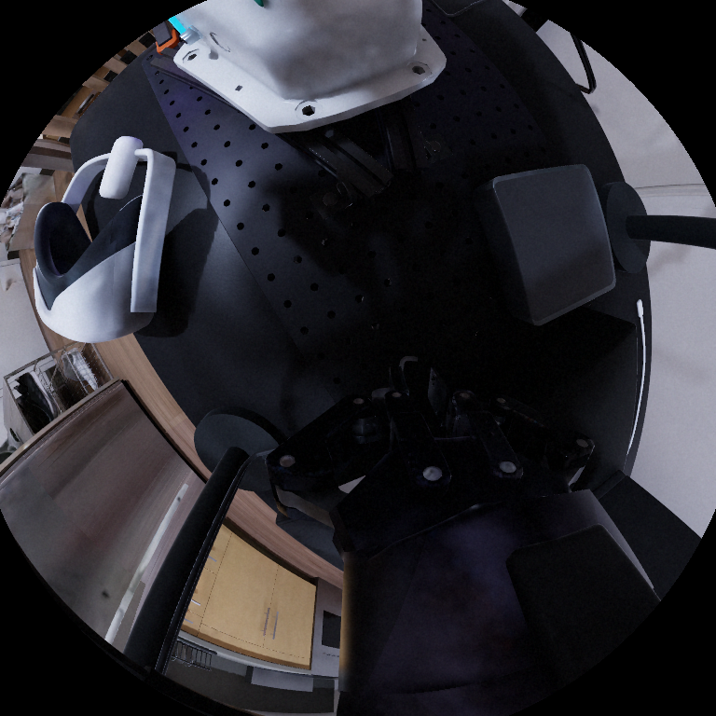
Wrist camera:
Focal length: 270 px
| sensor-to-headset at column 113, row 278 distance (inches) | 5.1 |
| pixel column 275, row 534/the small computer at column 544, row 243 closer to camera | small computer at column 544, row 243 |
| line length the small computer at column 544, row 243 to the headset at column 113, row 278 (inches) | 12.5 |
| further back: pixel column 382, row 462 or pixel column 250, row 601 | pixel column 250, row 601 |
| farther from lens, pixel column 180, row 404 or pixel column 253, row 608 | pixel column 253, row 608 |
| estimated depth of pixel column 177, row 542 (inches) | 5.1 |
| pixel column 485, row 398 depth value (inches) | 7.6 |
| pixel column 180, row 404 to pixel column 250, row 601 straight line (inches) | 65.1 |
